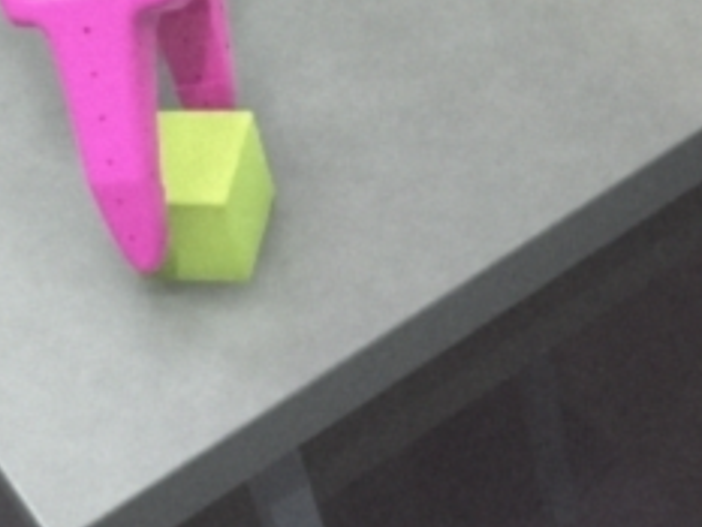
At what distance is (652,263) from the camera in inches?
24.97

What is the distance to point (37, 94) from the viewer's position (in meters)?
0.545

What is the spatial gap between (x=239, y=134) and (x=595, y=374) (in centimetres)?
84.5

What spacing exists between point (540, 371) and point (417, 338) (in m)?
0.719

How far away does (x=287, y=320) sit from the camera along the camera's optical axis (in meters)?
0.474

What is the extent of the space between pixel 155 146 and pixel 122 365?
6.0 cm

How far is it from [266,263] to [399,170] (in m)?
0.043

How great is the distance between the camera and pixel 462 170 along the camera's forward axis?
49.7cm

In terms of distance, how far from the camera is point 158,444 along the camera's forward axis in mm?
456

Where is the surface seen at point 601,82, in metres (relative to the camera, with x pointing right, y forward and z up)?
(0.064, 0.510, 0.047)

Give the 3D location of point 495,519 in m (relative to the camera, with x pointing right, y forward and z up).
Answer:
(0.096, 1.319, -0.170)

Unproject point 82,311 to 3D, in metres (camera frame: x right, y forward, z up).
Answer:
(-0.067, 0.488, -0.012)

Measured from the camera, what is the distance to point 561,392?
4.482 ft

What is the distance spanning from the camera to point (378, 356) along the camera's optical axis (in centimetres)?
46.9

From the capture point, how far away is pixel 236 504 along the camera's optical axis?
0.589m

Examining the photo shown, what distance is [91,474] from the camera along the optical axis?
0.454 metres

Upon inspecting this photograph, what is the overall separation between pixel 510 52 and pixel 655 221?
132 mm
